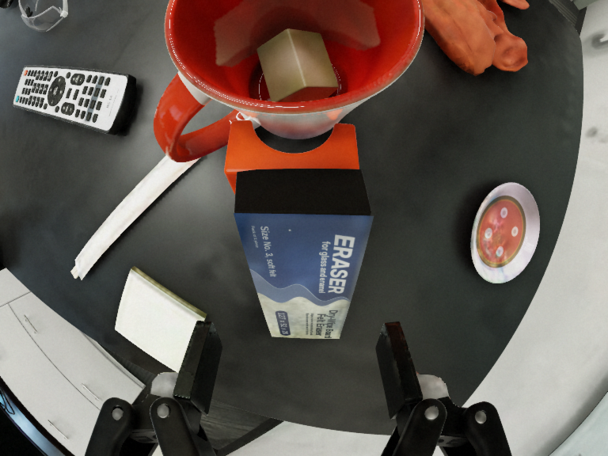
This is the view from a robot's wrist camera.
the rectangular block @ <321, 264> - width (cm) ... 4.9
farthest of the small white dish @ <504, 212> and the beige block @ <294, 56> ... small white dish
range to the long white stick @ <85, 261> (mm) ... 187
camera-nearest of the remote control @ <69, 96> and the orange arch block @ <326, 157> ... orange arch block
